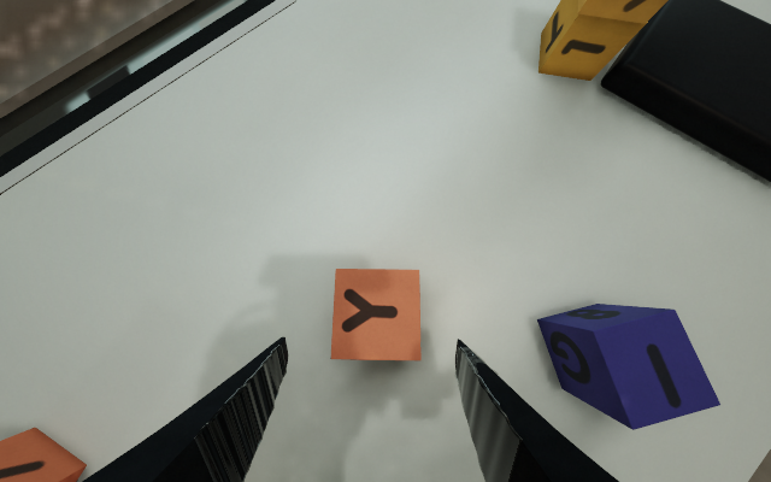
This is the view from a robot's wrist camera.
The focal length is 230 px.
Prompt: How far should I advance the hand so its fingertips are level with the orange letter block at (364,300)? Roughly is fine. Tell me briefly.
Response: Close to 3 centimetres.

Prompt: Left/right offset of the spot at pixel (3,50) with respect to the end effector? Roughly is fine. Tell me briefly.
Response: Looks like 34 centimetres to the left.

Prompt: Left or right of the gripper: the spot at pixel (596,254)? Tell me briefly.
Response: Confirmed: right.

